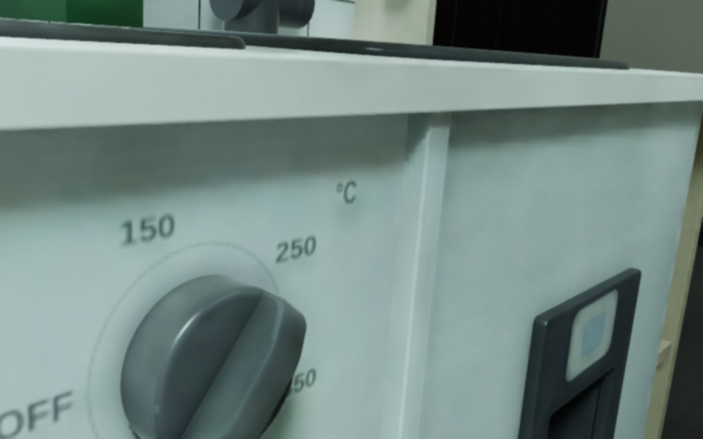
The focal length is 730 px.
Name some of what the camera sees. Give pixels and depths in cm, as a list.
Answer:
- oven knob (177, 356): 14.0 cm

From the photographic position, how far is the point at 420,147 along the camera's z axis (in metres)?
0.202

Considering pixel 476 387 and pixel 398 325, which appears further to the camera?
pixel 476 387

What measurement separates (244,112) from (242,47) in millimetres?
58

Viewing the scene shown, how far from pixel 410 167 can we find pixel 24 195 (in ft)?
0.359

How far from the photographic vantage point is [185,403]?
0.472 feet

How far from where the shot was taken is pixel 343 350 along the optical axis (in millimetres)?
203

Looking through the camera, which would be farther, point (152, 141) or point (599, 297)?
point (599, 297)

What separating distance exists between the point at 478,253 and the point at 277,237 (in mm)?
95

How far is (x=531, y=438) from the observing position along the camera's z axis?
11.88 inches

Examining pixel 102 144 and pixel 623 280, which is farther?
pixel 623 280

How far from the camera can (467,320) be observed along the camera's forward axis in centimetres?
25.1

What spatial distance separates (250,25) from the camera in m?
0.434

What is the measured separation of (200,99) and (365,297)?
3.54 inches

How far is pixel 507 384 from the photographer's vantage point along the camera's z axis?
0.943 ft

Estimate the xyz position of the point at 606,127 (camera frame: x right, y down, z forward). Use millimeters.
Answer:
(109, -39, 311)

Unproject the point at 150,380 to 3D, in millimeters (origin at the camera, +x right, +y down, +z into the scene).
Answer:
(-38, 31, 139)

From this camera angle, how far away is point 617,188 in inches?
13.24
